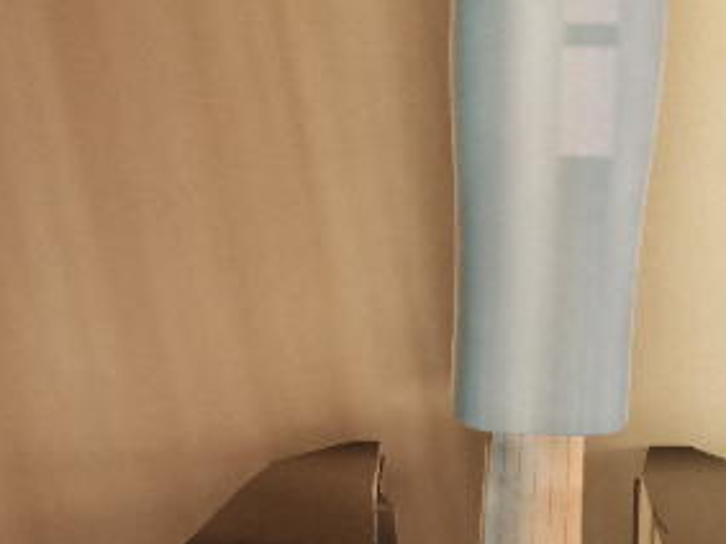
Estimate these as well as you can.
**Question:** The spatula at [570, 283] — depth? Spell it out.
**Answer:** Eleven centimetres

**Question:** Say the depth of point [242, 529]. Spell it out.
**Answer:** Eleven centimetres

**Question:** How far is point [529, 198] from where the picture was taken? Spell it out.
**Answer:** Eleven centimetres

